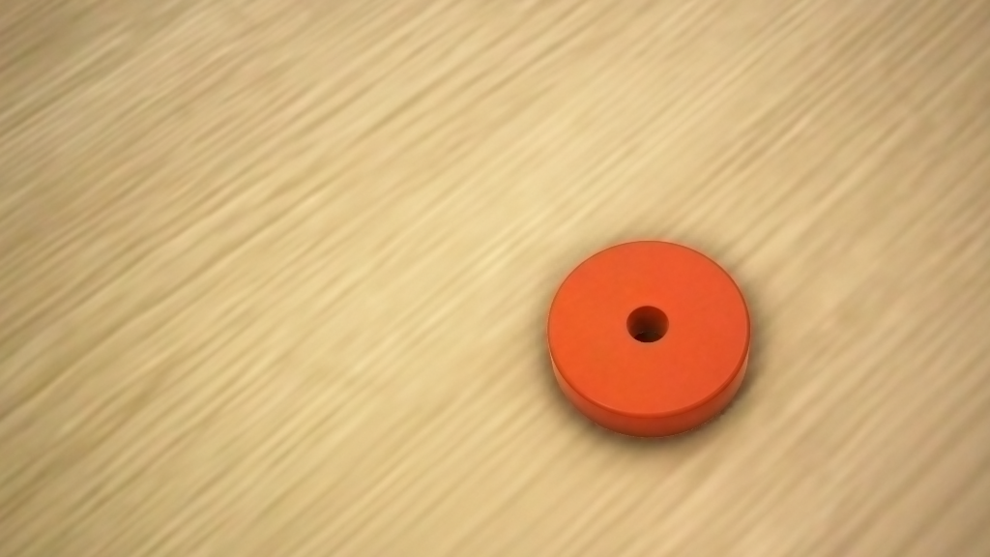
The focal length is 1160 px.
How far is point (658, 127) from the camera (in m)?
0.241
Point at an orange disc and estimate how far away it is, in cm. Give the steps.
Position in the image: (638, 275)
Opposite edges: (547, 339), (749, 339)
Apparent size = 749 - 547 = 202 px
Physical size ≈ 3.6 cm
Distance from the camera = focal length × physical size / apparent size = 1160 × 3.6 / 202 = 20.7 cm
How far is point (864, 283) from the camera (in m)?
0.217
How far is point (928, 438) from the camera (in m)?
0.200
